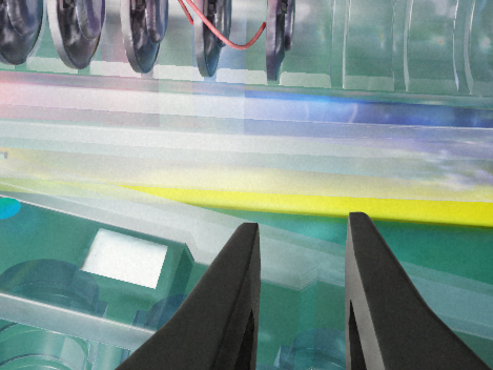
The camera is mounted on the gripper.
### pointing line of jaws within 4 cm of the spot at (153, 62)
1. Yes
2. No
2.

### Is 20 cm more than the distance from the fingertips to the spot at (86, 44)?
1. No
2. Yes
2.

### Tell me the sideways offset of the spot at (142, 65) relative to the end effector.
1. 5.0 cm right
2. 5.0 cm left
2.

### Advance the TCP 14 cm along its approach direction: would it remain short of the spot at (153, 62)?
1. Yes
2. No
2.

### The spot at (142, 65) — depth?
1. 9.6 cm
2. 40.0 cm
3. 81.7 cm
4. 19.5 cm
4.

